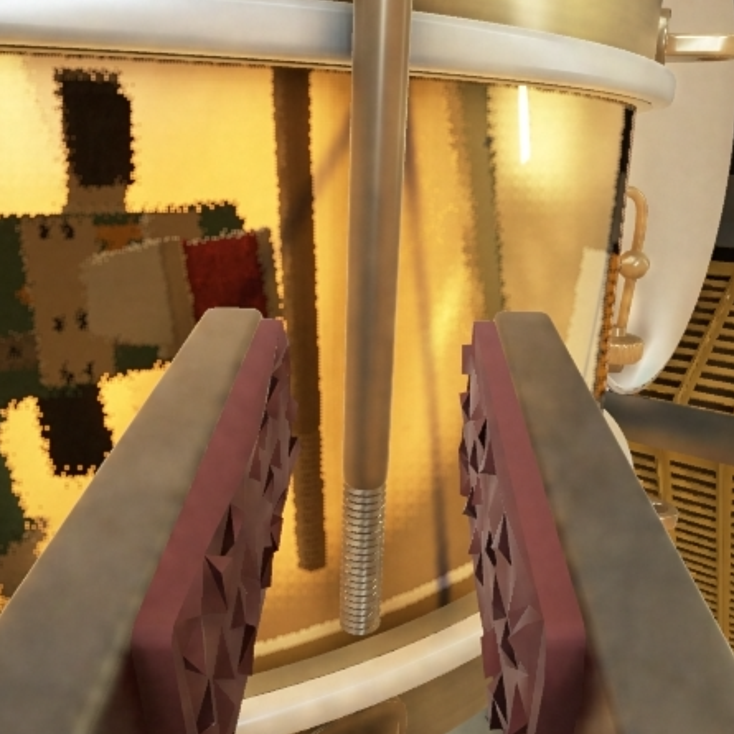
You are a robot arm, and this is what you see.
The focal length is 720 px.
**Compute the depth of the brass tension rod near <386, 20> in camera coordinates.**
81 mm

**Please tell me the depth of the point at <437, 310> as seen from the camera.**
118 mm

**Depth of the point at <131, 296> from the viewer?**
96 mm

**Along the camera's depth axis, how much farther is the point at <307, 218> than the point at <395, 20>?**
21 mm

